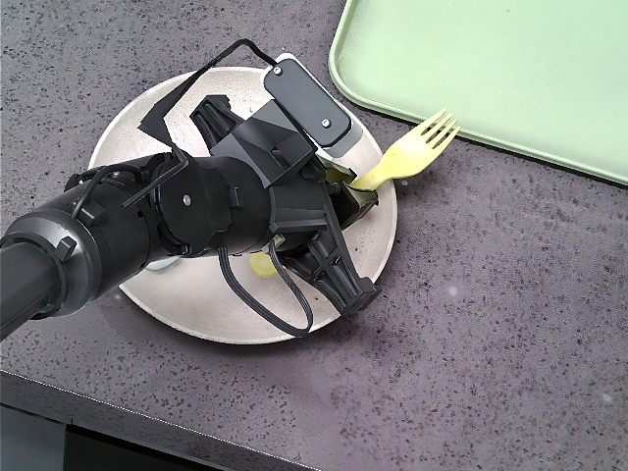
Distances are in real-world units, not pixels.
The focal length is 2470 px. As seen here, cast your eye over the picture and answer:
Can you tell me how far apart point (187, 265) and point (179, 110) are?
0.109 metres

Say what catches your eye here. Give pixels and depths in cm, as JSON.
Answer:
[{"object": "yellow fork", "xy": [414, 160], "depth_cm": 154.9}]

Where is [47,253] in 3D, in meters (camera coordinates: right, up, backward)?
(-0.135, -0.009, -1.248)

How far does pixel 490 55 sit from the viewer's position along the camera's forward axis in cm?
165.0

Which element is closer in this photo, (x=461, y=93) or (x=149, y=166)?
(x=149, y=166)

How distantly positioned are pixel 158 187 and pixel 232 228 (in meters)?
0.079

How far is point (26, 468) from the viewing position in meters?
1.681

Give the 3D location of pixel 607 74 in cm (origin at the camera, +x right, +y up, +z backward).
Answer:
(19.7, 10.8, -165.3)

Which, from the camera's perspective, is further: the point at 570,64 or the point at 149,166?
the point at 570,64

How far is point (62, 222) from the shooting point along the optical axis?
1254 mm

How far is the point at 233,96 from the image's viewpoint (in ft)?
5.240

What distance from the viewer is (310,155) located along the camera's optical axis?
1.408 metres

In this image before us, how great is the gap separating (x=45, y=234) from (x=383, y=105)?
16.04 inches

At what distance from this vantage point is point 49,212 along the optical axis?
1.259 metres

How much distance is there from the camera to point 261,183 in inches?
55.31

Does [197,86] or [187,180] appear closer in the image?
[187,180]

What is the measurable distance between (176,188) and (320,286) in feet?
0.540

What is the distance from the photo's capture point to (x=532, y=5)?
1.672m
